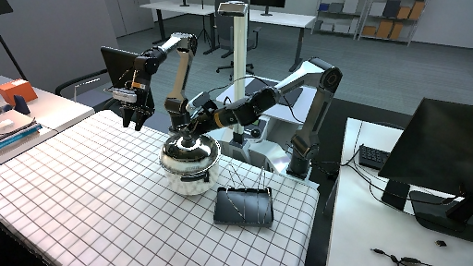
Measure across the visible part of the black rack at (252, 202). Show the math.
Real size ≈ 20.2 cm
Edge pixels: (217, 194), (272, 197)
Apparent size = √((272 - 217)² + (197 - 194)²) = 55 px
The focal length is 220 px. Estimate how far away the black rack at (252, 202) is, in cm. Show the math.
Depth = focal length × real size / apparent size = 220 × 20.2 / 55 = 80.8 cm
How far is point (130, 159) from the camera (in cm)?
95.9
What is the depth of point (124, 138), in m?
1.074
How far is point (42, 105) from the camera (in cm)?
129.7
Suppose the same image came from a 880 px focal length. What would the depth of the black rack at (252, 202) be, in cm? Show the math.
Depth = focal length × real size / apparent size = 880 × 20.2 / 55 = 323.2 cm
